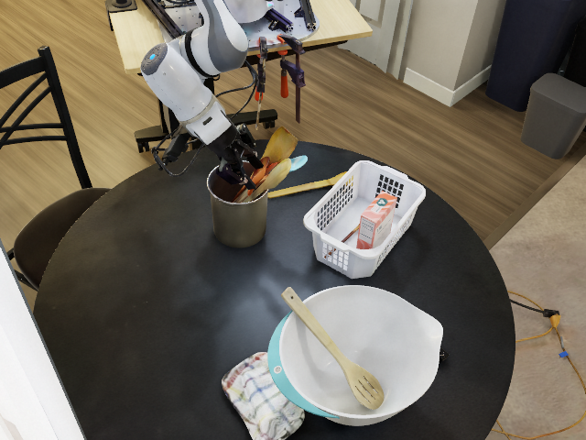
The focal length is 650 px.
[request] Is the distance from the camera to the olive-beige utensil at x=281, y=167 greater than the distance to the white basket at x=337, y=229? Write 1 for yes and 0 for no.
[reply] 0
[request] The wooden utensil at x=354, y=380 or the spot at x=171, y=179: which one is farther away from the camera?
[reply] the spot at x=171, y=179
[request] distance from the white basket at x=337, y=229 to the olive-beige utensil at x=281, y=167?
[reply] around 0.29 m
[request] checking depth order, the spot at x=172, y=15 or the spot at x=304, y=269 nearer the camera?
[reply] the spot at x=304, y=269
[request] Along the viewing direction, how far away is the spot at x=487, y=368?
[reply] around 1.36 m
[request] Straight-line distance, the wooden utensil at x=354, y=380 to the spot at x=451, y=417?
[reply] around 0.21 m
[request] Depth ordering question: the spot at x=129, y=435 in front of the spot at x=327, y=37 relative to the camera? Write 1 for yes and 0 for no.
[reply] 1
